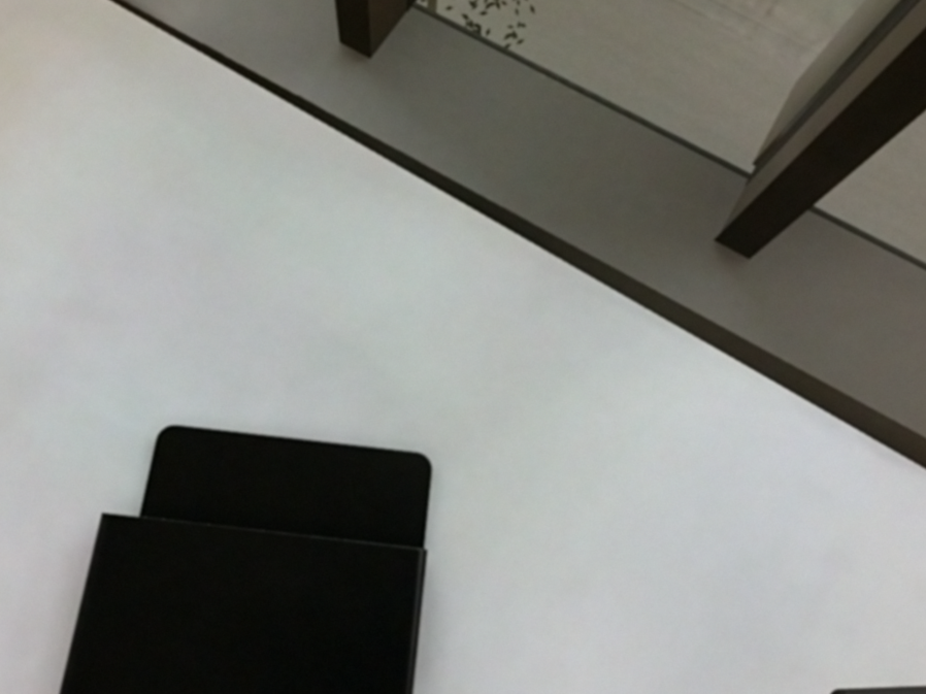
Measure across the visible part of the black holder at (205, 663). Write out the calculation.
Actual size: about 12.2 cm
Opposite edges: (85, 580), (420, 619)
Size in pixels = sqrt((420 - 85)^2 + (619 - 580)^2) = 337 px
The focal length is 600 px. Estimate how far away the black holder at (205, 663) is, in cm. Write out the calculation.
Depth = focal length * actual size / size in pixels = 600 * 12.2 / 337 = 21.7 cm
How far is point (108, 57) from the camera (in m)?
0.321
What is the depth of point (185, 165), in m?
0.306
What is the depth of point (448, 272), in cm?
29.4
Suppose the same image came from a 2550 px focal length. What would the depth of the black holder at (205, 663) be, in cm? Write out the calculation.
Depth = focal length * actual size / size in pixels = 2550 * 12.2 / 337 = 92.3 cm
